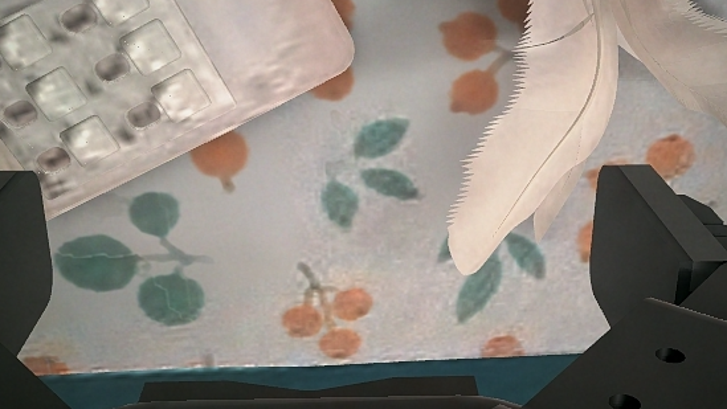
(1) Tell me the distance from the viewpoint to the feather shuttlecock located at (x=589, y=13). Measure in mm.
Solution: 363
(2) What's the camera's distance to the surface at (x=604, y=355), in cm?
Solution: 8.0
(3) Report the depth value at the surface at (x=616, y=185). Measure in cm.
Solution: 13.6
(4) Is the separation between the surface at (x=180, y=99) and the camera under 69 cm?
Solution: yes
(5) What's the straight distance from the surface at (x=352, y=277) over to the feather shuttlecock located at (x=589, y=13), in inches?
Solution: 6.9
